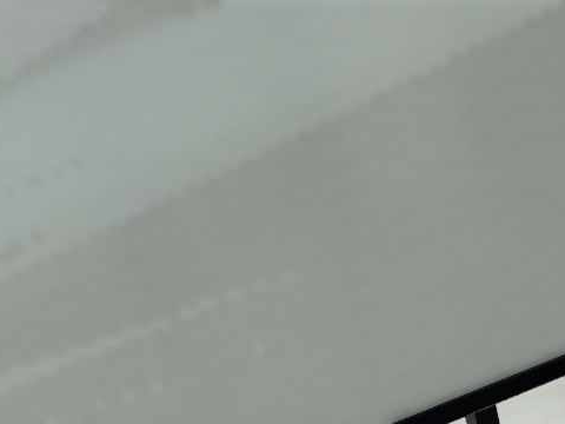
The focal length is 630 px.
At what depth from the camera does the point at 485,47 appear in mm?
468

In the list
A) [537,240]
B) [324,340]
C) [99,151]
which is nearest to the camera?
[99,151]

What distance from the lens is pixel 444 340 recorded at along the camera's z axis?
487mm

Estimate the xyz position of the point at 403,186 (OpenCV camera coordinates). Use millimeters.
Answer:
(90, -19, 465)

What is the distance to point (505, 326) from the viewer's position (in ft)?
1.636

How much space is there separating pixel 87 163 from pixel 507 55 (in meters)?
0.317

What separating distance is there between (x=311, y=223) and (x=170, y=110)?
127 mm

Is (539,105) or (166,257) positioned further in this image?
(539,105)

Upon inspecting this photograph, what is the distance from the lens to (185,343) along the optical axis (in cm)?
44.0

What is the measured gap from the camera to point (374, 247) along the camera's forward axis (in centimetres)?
46.5

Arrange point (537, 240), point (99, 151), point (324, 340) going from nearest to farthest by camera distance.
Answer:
point (99, 151) < point (324, 340) < point (537, 240)

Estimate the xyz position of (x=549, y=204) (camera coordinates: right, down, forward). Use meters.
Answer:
(0.210, -0.006, 0.496)

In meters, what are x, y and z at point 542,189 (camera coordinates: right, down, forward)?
(0.204, -0.018, 0.493)

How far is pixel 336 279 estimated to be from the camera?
0.461 metres

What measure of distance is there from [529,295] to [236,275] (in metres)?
0.238

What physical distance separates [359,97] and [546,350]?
0.259 m

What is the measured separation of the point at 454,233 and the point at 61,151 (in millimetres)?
291

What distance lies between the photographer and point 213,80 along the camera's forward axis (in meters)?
0.425

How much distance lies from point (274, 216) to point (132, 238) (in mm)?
100

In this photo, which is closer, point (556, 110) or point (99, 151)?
point (99, 151)

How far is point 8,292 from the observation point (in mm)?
409

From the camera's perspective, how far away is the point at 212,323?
1.453 ft
